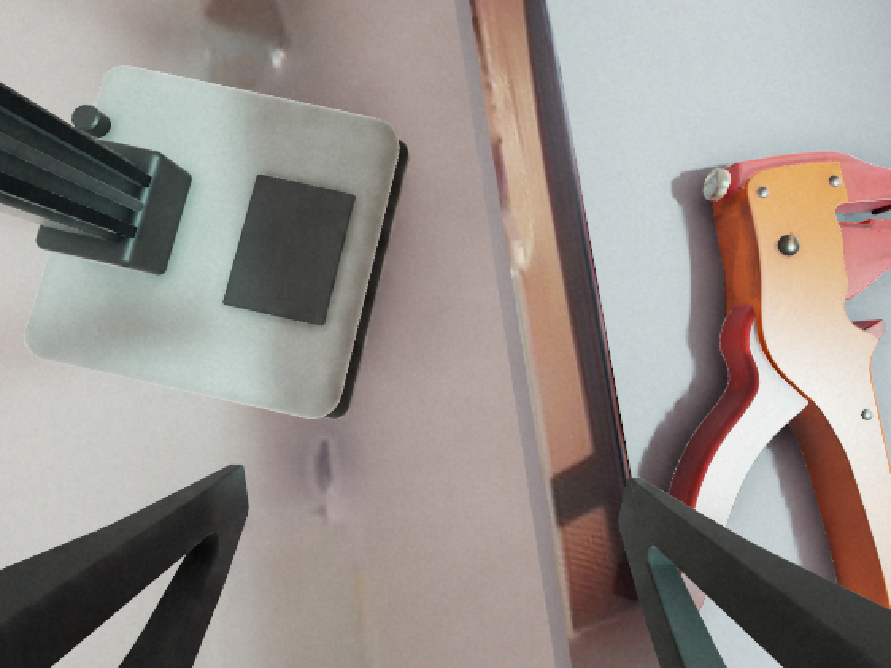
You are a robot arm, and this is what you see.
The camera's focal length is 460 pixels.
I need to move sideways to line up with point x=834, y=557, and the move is 14.3 centimetres to the right.
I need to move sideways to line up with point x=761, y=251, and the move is 11.1 centimetres to the right.
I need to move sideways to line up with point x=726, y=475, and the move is 9.6 centimetres to the right.
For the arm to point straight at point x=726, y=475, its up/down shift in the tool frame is 2.5 centimetres down.
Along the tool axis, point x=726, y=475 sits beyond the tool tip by 3.7 centimetres.
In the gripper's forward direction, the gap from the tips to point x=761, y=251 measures 6.6 centimetres.
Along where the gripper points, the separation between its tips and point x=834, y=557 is 3.8 centimetres.
